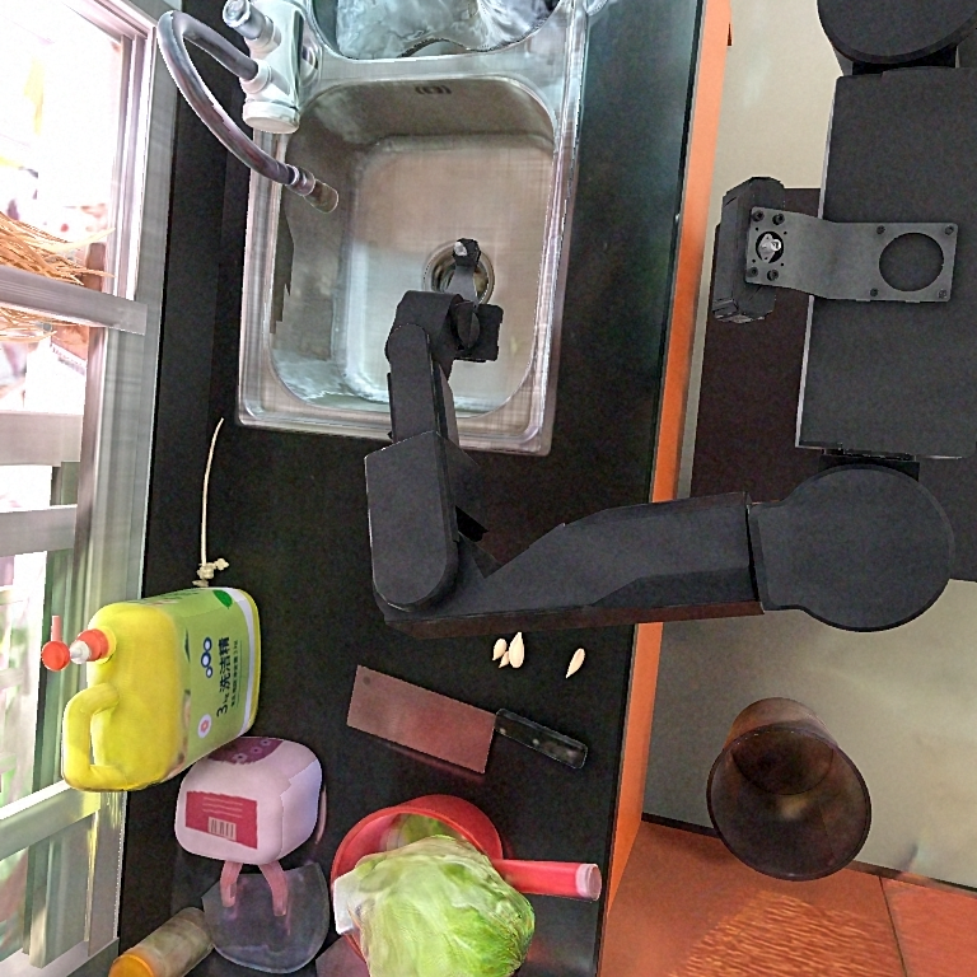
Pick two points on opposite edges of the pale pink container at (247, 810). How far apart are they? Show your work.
Real size ≈ 17.5 cm
Opposite edges: (232, 877), (262, 738)
Apparent size = √((262 − 232)² + (877 − 738)²) = 142 px
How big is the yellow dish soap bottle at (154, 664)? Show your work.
Real size ≈ 20.1 cm
Opposite edges: (143, 598), (174, 777)
Apparent size = √((174 − 143)² + (777 − 598)²) = 182 px
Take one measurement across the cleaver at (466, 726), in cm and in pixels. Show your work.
Real size ≈ 7.6 cm
Opposite edges: (455, 764), (473, 706)
Apparent size = √((473 − 455)² + (764 − 706)²) = 61 px
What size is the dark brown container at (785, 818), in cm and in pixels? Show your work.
Real size ≈ 25.1 cm
Opposite edges: (721, 840), (844, 751)
Apparent size = √((844 − 721)² + (840 − 751)²) = 152 px
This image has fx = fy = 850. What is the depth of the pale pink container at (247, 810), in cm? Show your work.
Distance from the camera = focal length × real size / apparent size = 850 × 17.5 / 142 = 104.8 cm
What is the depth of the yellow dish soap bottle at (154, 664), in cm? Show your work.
Distance from the camera = focal length × real size / apparent size = 850 × 20.1 / 182 = 93.9 cm
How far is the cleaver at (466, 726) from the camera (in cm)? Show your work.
Distance from the camera = focal length × real size / apparent size = 850 × 7.6 / 61 = 105.9 cm
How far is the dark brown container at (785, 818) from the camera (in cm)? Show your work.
Distance from the camera = focal length × real size / apparent size = 850 × 25.1 / 152 = 140.4 cm
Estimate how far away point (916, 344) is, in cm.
58.2
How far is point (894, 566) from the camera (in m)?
0.591
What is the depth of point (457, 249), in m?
0.995
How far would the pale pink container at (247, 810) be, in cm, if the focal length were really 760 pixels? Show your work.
Distance from the camera = focal length × real size / apparent size = 760 × 17.5 / 142 = 93.7 cm
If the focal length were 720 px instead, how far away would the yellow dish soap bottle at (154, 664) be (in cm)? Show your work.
Distance from the camera = focal length × real size / apparent size = 720 × 20.1 / 182 = 79.5 cm
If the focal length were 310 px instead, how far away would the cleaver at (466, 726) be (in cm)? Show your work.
Distance from the camera = focal length × real size / apparent size = 310 × 7.6 / 61 = 38.6 cm
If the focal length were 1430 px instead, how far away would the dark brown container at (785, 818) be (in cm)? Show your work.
Distance from the camera = focal length × real size / apparent size = 1430 × 25.1 / 152 = 236.1 cm
